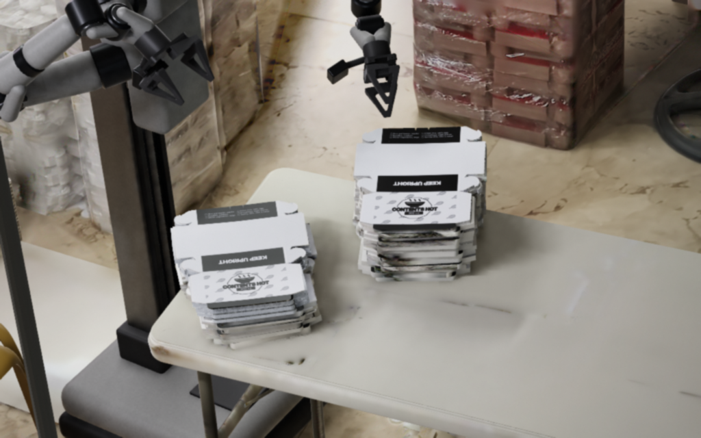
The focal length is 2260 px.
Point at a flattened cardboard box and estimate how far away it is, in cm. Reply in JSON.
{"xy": [410, 170], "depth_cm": 453.5}
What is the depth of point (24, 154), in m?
5.903
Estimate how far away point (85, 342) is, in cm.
556.0
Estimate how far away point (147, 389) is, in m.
5.113
